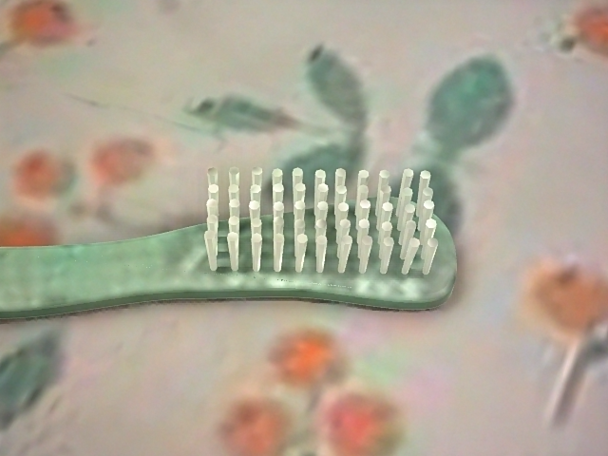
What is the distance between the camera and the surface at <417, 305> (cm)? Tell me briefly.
Maybe 32.6 centimeters.
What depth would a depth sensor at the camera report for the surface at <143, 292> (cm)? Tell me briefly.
About 32.3 centimeters.
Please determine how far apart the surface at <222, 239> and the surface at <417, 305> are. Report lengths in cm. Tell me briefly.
Looks like 5.4 centimeters.
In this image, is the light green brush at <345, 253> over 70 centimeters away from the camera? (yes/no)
No.
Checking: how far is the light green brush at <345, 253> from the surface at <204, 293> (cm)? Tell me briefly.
Looks like 3.9 centimeters.
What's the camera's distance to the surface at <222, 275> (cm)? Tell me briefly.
It's roughly 32.5 centimeters from the lens.
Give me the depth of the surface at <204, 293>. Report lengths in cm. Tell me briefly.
Somewhere near 32.5 centimeters.
